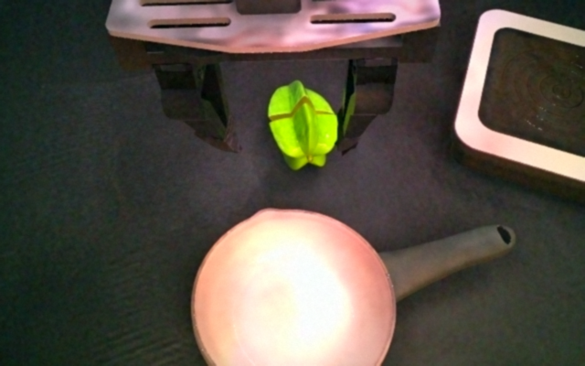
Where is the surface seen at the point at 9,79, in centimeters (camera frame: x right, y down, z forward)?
(-22.9, -8.4, 42.3)

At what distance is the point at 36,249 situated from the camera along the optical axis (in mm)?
347

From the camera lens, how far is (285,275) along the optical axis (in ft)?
1.116

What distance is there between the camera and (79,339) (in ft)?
1.040

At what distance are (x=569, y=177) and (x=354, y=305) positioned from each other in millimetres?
170

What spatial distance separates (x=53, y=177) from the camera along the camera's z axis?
37.6 centimetres

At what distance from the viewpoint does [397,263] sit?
322 mm

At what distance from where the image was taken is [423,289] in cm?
34.3

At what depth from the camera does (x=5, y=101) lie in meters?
0.411

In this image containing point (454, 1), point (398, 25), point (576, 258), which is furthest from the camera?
point (454, 1)

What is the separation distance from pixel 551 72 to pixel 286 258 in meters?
0.252

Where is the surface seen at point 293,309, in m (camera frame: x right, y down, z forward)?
(0.001, 0.080, 0.329)

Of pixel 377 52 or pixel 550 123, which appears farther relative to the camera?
pixel 550 123

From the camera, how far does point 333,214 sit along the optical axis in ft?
1.212

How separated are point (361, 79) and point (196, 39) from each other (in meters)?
0.082

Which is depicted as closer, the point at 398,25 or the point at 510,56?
the point at 398,25

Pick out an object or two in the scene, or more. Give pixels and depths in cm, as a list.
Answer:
- pan [311,286]: 33.8 cm
- green starfruit [293,133]: 36.5 cm

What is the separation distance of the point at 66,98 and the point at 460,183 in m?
0.313
